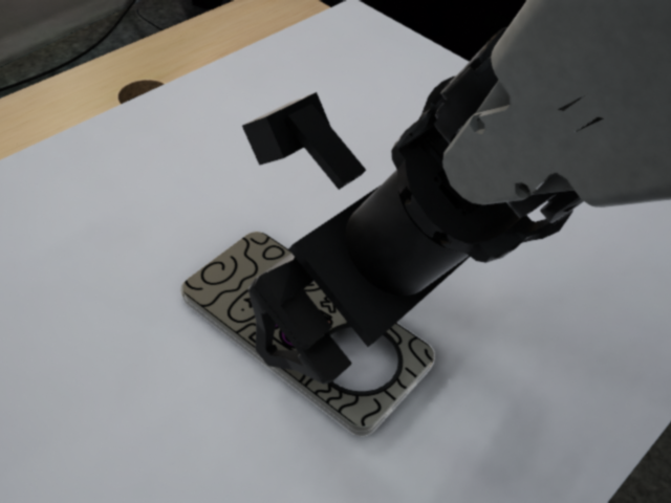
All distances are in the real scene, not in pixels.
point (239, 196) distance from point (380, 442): 9 in
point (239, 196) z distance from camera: 22 in
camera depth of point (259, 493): 16 in
